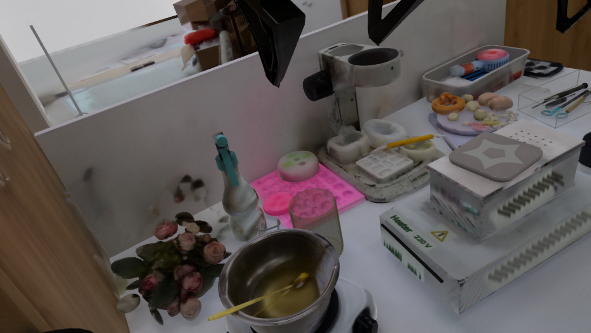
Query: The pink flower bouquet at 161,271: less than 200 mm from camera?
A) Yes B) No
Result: B
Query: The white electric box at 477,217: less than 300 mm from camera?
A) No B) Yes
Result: A
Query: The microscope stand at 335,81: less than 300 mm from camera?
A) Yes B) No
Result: B
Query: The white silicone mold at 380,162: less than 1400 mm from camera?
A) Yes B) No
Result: A
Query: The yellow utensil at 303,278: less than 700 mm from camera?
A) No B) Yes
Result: B
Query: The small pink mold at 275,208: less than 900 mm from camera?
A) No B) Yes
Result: B
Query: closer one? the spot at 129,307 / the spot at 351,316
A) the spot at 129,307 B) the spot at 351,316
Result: B
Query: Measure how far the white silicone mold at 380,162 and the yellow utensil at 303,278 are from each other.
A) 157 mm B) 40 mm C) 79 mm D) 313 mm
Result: D
